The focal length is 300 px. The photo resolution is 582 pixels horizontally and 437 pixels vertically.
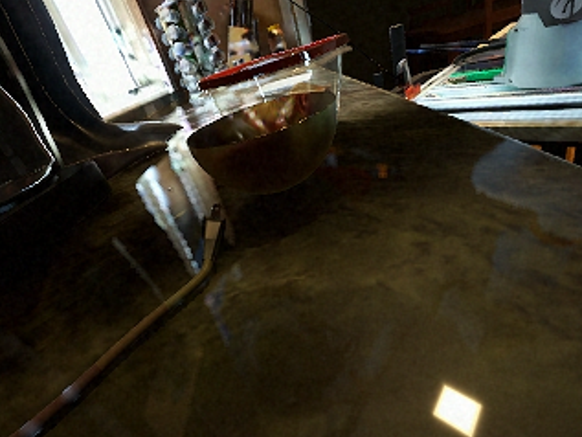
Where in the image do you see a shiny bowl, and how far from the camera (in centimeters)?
[292, 145], 18.3 centimeters

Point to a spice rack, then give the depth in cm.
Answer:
[190, 54], 105.9 cm

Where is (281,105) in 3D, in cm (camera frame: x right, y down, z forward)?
(-1.3, -11.1, 27.4)

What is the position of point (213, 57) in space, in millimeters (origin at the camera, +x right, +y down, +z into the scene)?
(-322, -648, 1095)

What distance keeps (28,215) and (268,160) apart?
229 mm

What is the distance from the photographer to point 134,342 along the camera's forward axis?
5.60 inches

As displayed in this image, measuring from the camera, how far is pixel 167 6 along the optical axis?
983 millimetres

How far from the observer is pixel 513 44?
1.604 ft

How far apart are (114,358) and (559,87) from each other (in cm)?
62.4

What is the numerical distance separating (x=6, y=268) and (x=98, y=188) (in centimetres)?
13.5

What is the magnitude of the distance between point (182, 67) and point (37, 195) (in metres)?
0.973

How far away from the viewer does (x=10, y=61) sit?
0.286 metres

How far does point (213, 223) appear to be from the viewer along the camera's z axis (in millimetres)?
188

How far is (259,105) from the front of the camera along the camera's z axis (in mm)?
276

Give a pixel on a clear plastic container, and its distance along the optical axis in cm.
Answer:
[303, 78], 26.4 cm

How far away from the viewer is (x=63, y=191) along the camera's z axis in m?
0.286

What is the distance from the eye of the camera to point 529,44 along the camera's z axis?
18.08 inches
